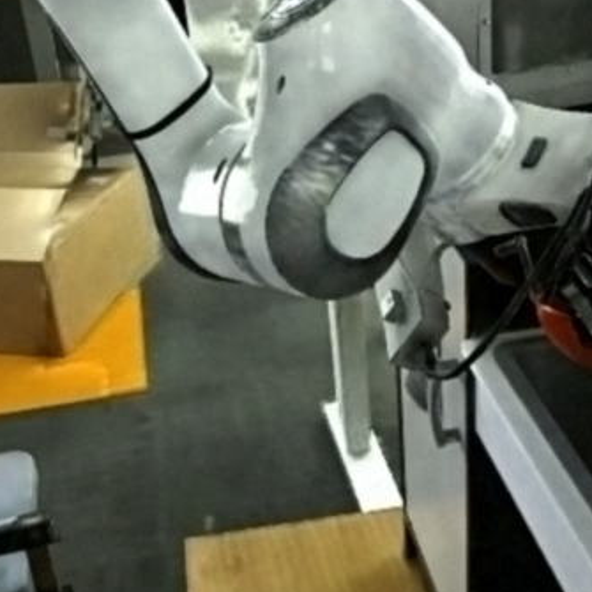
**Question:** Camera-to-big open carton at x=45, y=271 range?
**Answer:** approx. 253.1cm

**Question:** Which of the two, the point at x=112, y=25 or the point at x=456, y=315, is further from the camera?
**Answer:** the point at x=456, y=315

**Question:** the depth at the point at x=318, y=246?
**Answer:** approx. 52.6cm

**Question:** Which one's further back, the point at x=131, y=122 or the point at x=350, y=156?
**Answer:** the point at x=131, y=122

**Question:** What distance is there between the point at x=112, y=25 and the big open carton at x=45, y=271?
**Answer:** approx. 203.0cm

